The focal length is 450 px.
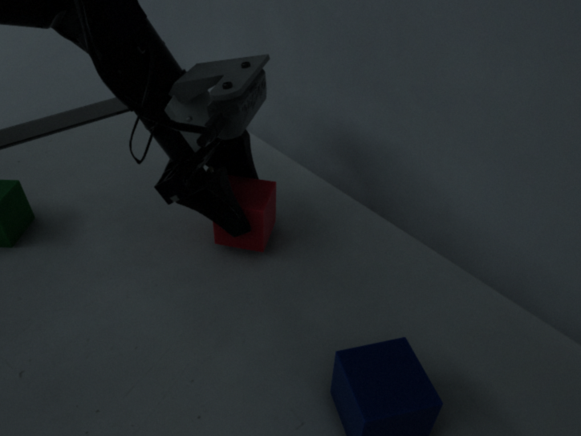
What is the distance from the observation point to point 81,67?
0.834 meters

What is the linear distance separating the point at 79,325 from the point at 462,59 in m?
0.375

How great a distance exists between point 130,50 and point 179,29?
383 mm

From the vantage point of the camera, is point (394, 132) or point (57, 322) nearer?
point (57, 322)

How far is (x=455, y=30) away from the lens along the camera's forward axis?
35.2 centimetres

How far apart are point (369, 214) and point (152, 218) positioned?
0.778 feet

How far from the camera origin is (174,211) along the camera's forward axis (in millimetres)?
497

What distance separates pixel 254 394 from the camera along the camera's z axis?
0.328 m

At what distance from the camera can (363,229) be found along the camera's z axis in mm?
479

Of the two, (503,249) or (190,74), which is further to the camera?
(503,249)

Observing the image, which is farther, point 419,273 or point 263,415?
point 419,273

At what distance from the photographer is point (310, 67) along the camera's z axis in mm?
493

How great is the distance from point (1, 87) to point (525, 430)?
0.874 meters

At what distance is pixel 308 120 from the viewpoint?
20.87 inches

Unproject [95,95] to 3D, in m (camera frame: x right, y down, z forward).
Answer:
(-0.323, -0.201, 0.731)

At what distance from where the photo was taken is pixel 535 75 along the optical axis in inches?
12.60

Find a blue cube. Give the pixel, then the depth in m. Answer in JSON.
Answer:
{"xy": [370, 401], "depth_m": 0.273}

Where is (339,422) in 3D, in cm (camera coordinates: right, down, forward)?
(3.3, 14.2, 31.3)
